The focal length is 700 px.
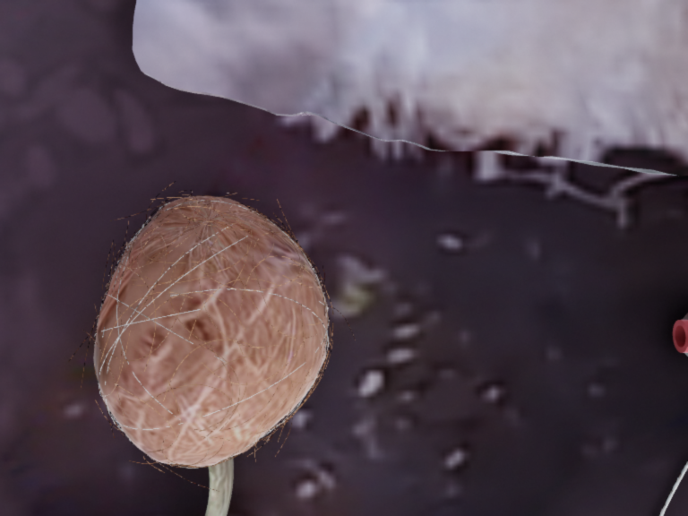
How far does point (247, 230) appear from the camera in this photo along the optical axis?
21.1 cm

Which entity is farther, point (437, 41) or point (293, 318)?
point (437, 41)

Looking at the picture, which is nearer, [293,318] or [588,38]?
[293,318]

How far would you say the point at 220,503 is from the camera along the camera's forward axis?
257 millimetres

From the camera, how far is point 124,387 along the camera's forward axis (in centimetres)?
19.7

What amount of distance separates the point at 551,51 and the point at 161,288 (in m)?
0.162

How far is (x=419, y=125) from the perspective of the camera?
26.5cm

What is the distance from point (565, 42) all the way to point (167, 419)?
0.620ft

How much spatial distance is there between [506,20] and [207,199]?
12.6cm

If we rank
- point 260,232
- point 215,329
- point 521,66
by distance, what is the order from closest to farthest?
1. point 215,329
2. point 260,232
3. point 521,66

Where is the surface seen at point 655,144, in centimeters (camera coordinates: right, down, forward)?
(11.2, -4.1, 25.3)

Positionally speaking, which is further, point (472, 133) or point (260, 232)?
point (472, 133)

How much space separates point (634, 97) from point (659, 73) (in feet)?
0.046

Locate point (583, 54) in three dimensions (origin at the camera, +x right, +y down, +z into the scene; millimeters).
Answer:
(87, -74, 256)

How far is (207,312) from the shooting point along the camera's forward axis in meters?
0.194

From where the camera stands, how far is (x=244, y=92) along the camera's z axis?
26.5 centimetres

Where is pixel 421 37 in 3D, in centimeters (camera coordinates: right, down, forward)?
(2.8, -8.1, 25.7)

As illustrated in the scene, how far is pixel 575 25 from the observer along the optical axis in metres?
0.255

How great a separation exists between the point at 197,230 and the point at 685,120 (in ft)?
0.585

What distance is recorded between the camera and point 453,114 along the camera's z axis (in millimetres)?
261

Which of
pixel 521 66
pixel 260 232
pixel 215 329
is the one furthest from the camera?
pixel 521 66

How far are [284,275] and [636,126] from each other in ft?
0.464

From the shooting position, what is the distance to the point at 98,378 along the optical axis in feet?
0.680
